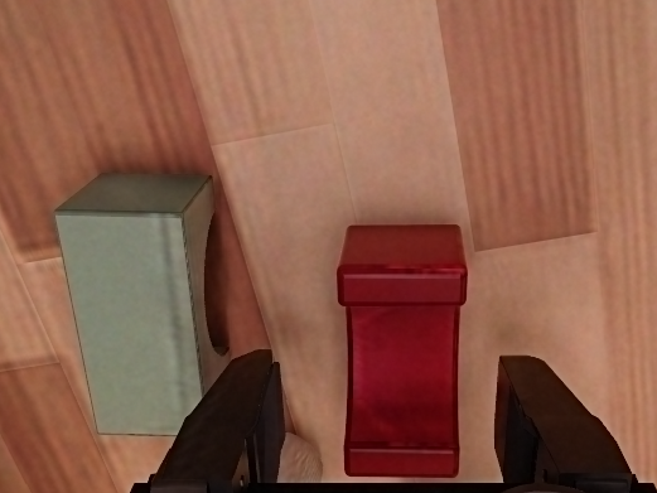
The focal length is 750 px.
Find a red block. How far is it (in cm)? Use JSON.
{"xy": [386, 334], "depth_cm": 19.4}
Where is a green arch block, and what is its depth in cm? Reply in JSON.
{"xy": [130, 346], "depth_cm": 17.7}
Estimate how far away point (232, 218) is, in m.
0.193
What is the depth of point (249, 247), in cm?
19.7
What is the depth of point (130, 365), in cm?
17.9
